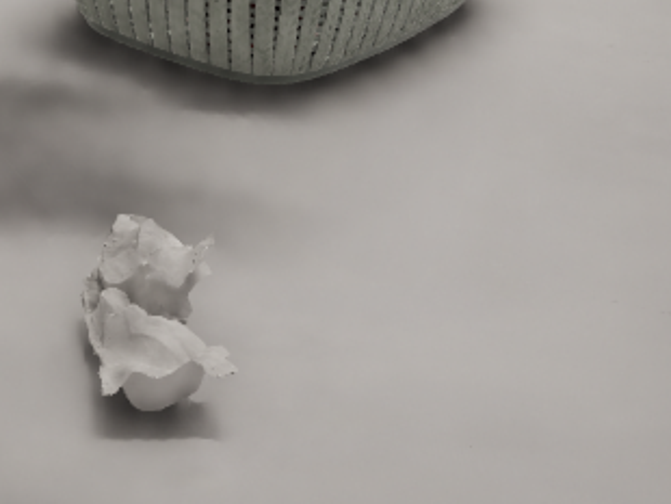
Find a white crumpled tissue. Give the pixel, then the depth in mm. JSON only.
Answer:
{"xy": [128, 293], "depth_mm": 988}

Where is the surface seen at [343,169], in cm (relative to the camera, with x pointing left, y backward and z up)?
(-0.3, -114.6, 3.3)

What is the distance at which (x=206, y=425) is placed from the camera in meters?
0.95

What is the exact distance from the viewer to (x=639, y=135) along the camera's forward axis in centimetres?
120.5

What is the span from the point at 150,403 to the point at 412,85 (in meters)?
0.32

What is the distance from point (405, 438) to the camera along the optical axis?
37.60 inches

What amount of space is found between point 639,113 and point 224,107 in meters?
0.18

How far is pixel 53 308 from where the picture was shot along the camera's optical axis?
1.02m

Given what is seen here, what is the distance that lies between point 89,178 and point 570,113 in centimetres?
22.3

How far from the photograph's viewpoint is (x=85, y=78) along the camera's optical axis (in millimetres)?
1207

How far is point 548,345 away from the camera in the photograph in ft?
3.36

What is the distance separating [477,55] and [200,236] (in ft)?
0.78

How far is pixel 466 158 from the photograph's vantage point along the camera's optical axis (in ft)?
3.83

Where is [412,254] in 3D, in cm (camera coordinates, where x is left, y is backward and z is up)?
(-2.9, -108.2, -0.1)

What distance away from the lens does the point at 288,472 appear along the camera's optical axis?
92.8 cm
